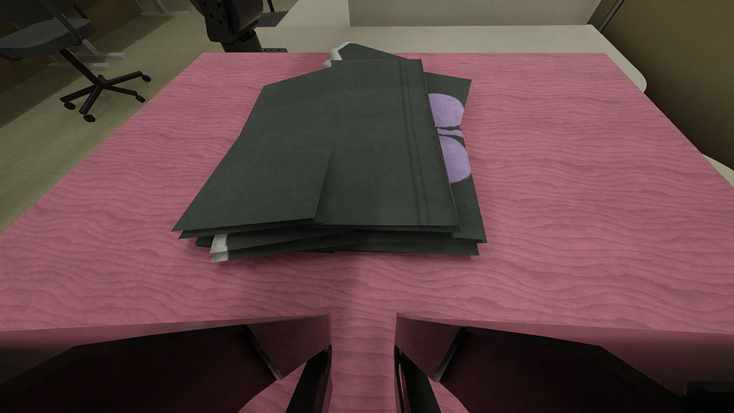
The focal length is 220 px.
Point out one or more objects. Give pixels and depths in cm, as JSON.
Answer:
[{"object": "folded dark garment", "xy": [305, 176], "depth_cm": 11.5}]

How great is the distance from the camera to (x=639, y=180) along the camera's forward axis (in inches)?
5.59

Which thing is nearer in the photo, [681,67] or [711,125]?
[711,125]

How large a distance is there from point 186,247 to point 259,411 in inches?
3.88

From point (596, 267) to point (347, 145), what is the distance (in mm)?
149

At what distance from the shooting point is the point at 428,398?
5.9 centimetres

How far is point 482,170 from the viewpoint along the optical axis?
0.503 feet

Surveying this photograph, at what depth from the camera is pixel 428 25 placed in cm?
54.8

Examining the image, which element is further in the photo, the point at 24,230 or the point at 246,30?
the point at 246,30

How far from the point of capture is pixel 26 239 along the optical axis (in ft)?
0.466

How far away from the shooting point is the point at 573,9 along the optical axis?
0.488 metres

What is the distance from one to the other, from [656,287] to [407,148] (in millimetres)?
142

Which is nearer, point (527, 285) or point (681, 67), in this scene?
point (527, 285)

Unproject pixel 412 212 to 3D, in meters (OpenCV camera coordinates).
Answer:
(0.022, 0.003, 0.104)

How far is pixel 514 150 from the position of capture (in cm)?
16.2

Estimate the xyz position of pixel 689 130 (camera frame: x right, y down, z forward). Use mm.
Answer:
(509, -121, 345)

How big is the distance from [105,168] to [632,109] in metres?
0.429

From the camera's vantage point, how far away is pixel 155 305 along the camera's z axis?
11.6 centimetres
